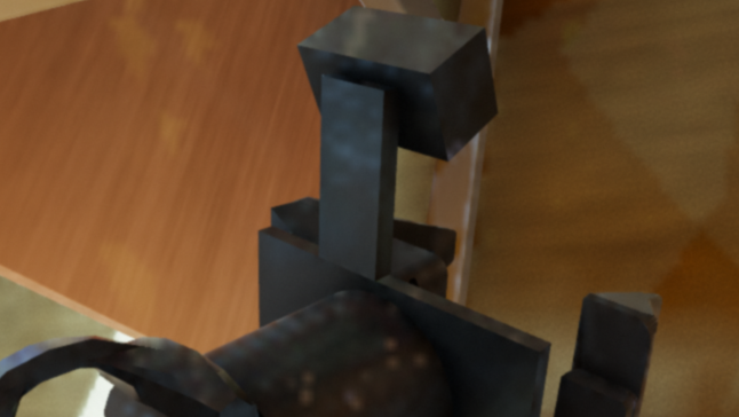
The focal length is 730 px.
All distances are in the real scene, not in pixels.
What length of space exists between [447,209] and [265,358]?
0.89 meters

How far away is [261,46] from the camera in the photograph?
976mm

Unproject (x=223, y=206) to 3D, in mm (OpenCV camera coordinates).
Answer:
(-172, -2, 886)

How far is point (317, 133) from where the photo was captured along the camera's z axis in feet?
3.54

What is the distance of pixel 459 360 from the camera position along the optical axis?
189 millimetres

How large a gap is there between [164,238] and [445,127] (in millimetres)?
676

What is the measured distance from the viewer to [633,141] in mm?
996

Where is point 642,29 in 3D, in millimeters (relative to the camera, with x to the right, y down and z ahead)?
(419, -276, 1084)

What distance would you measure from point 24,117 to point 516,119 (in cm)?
69.1

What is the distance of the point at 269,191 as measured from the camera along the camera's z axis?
96.6 centimetres

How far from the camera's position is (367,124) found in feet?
0.56

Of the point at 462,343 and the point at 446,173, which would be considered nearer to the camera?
the point at 462,343

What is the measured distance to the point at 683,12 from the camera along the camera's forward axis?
41.88 inches

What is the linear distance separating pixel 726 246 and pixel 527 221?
0.27 meters

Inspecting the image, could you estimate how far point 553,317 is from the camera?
0.93 m

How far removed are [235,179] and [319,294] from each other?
0.71 metres

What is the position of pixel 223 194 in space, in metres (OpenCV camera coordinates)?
(-0.172, -0.017, 0.888)

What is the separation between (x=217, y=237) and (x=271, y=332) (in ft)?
2.31

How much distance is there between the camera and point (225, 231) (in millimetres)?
886
